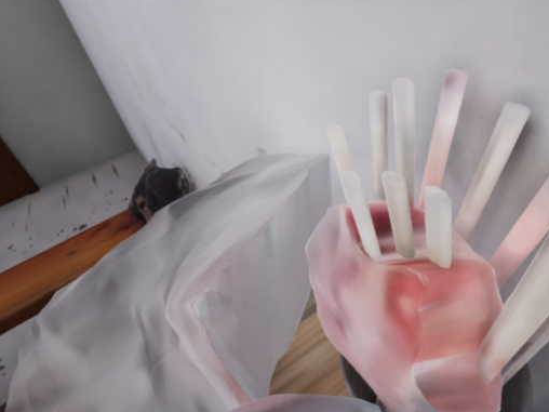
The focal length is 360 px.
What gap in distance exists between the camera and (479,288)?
10.5cm

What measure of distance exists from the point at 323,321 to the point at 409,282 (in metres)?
0.059

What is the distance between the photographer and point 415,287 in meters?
0.108

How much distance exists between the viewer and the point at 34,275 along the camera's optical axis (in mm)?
863

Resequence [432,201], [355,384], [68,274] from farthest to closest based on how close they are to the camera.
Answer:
[68,274] > [355,384] > [432,201]

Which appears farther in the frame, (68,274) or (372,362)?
(68,274)

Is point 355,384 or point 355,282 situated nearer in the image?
point 355,282

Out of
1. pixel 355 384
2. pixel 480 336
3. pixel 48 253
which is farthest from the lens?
pixel 48 253

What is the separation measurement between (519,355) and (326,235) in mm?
78

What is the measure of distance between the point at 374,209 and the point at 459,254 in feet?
0.106

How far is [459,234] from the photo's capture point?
139 mm

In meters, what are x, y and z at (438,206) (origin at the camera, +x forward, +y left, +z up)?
(0.091, -0.042, 0.000)

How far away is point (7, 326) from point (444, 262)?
95.2 centimetres

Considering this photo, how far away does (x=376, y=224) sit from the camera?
0.408ft

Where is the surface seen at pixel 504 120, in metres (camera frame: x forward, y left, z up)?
(0.118, -0.076, 0.028)

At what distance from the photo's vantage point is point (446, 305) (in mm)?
108

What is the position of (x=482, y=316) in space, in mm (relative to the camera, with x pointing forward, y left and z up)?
(110, -64, -34)

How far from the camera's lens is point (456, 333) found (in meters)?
0.113

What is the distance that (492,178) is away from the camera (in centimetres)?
12.4

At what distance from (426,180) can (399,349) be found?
0.213 feet

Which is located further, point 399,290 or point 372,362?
point 372,362

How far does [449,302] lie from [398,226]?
0.090 ft

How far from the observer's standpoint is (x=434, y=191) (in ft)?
0.306
